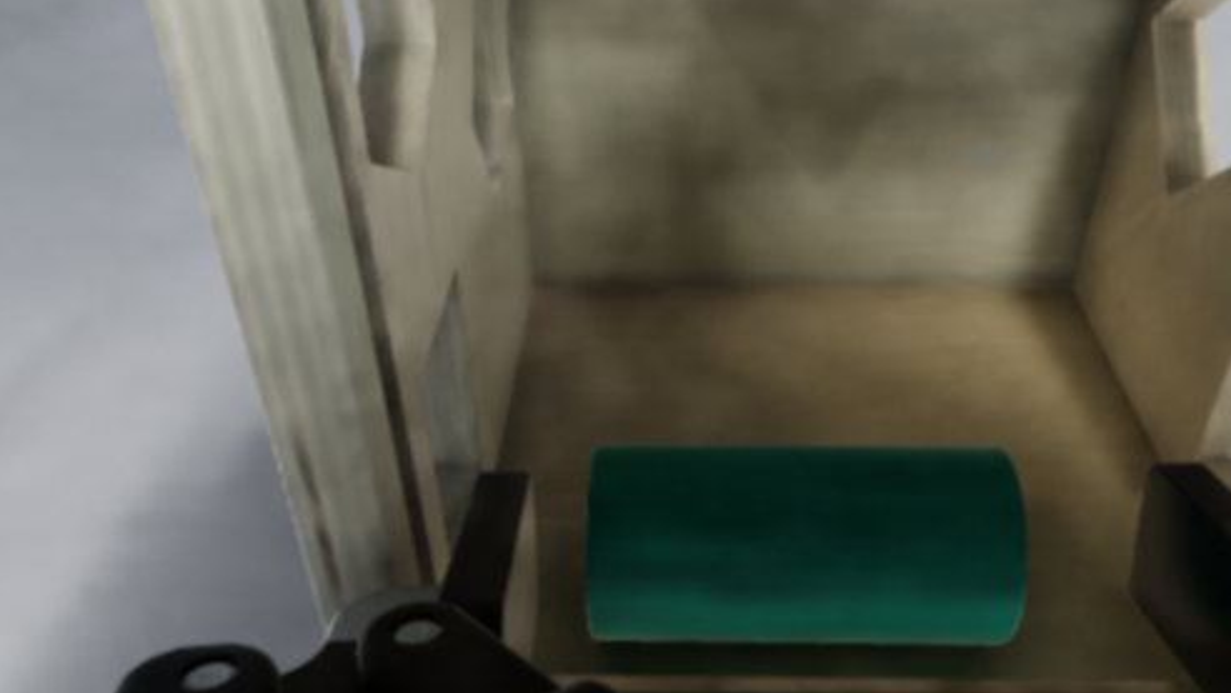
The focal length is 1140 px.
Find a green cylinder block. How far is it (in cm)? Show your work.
Location: (741, 561)
Edge pixels: (585, 542), (1028, 545)
Size in pixels = sqrt((1028 - 585)^2 + (545 - 542)^2) = 443 px
Real size: about 6.0 cm
Distance from the camera = focal length * real size / size in pixels = 1140 * 6.0 / 443 = 15.4 cm
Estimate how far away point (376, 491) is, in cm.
12.7
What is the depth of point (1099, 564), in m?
0.19
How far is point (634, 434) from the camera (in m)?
0.21
